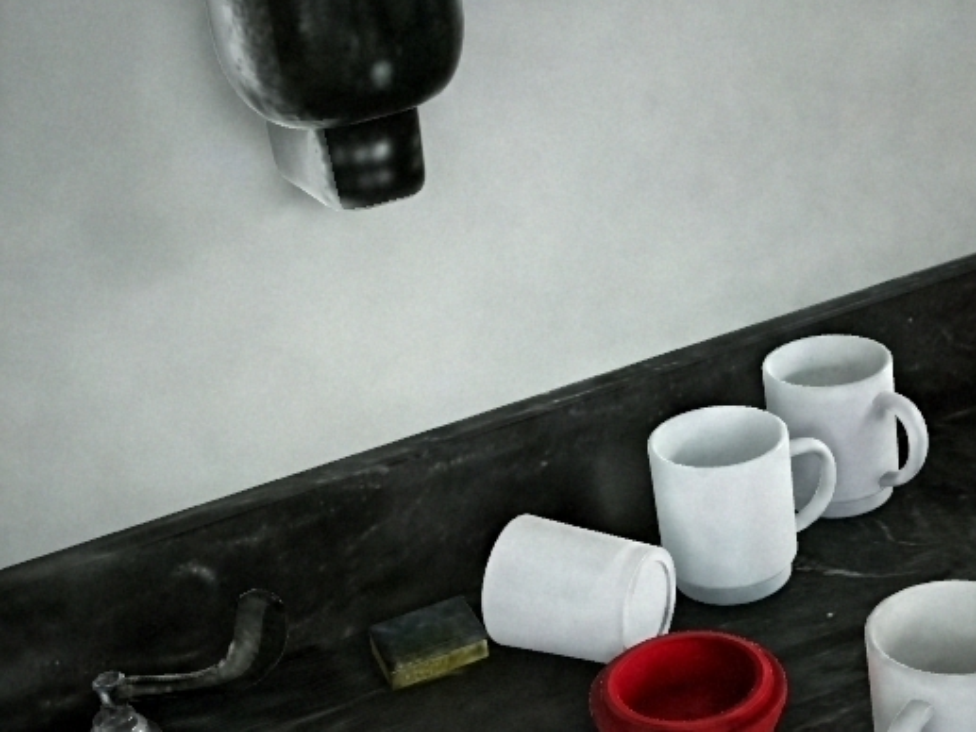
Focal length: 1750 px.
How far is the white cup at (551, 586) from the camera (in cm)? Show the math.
Real size ≈ 10.6 cm
Opposite edges: (485, 573), (673, 611)
Size in the image = √((673 − 485)² + (611 − 573)²) = 192 px
Depth = focal length × real size ÷ size in the image = 1750 × 10.6 ÷ 192 = 96.6 cm
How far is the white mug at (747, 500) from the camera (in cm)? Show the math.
Real size ≈ 11.1 cm
Opposite edges: (734, 405), (761, 598)
Size in the image = √((761 − 734)² + (598 − 405)²) = 195 px
Depth = focal length × real size ÷ size in the image = 1750 × 11.1 ÷ 195 = 99.6 cm
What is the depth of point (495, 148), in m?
0.989
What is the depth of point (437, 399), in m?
1.016
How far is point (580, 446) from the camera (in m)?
1.040
